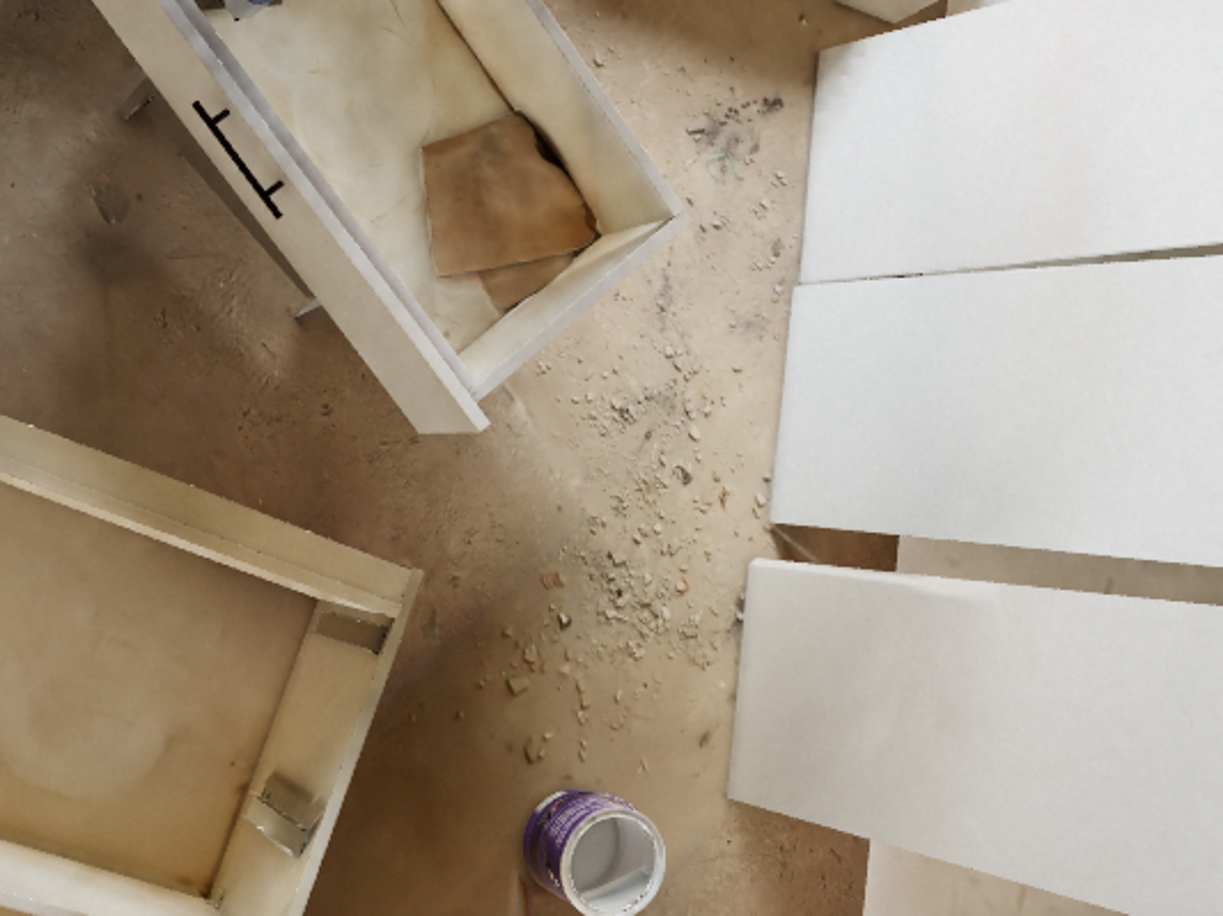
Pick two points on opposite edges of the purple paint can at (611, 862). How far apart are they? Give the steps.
Physical span ≈ 23.7 cm
Opposite edges: (534, 812), (655, 890)
Apparent span = √((655 − 534)² + (890 − 812)²) = 144 px
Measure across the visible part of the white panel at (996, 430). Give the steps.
Physical span ≈ 42.0 cm
Opposite edges: (996, 271), (996, 543)
Apparent span = 543 − 271 = 272 px
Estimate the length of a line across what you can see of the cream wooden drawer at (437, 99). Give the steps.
Physical span ≈ 43.1 cm
Opposite edges: (266, 230), (550, 13)
Apparent span = √((550 − 266)² + (230 − 13)²) = 357 px
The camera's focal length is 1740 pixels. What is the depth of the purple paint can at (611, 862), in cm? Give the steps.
Distance from the camera = focal length × physical span / apparent span = 1740 × 23.7 / 144 = 286.4 cm
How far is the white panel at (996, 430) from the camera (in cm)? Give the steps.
Distance from the camera = focal length × physical span / apparent span = 1740 × 42.0 / 272 = 268.7 cm
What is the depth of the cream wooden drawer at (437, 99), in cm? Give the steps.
Distance from the camera = focal length × physical span / apparent span = 1740 × 43.1 / 357 = 210.1 cm
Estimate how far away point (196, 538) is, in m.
2.276
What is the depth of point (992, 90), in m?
2.729
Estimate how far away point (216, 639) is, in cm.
269.2
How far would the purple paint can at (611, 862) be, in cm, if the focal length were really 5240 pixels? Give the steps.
Distance from the camera = focal length × physical span / apparent span = 5240 × 23.7 / 144 = 862.4 cm
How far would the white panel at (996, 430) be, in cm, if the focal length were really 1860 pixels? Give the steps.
Distance from the camera = focal length × physical span / apparent span = 1860 × 42.0 / 272 = 287.2 cm
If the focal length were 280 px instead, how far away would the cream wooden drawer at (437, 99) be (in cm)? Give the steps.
Distance from the camera = focal length × physical span / apparent span = 280 × 43.1 / 357 = 33.8 cm
